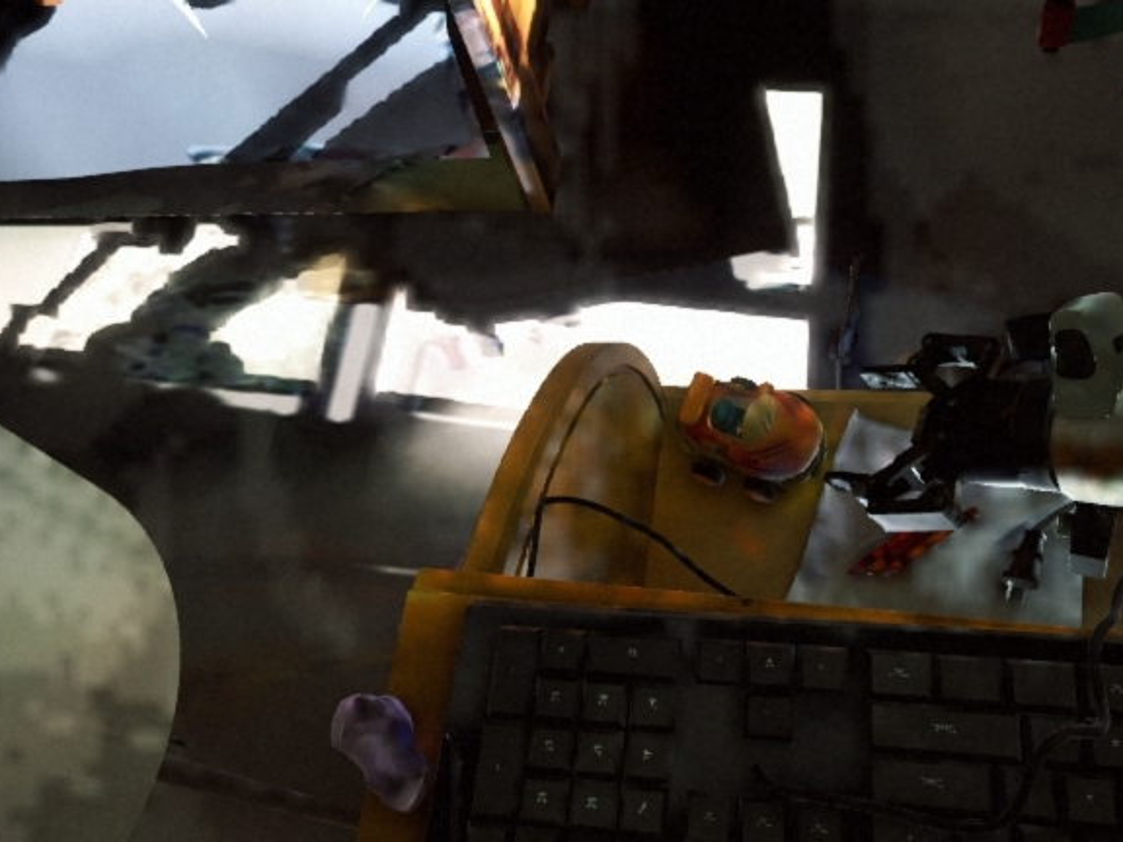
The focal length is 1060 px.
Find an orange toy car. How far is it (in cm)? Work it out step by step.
Position in the image: (755, 420)
Opposite edges: (678, 413), (824, 461)
Size in pixels = √((824 − 678)² + (461 − 413)²) = 154 px
Actual size ≈ 12.7 cm
Distance = focal length × actual size / size in pixels = 1060 × 12.7 / 154 = 87.4 cm
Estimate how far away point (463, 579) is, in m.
0.465
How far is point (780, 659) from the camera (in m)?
0.397
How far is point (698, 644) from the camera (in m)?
0.409
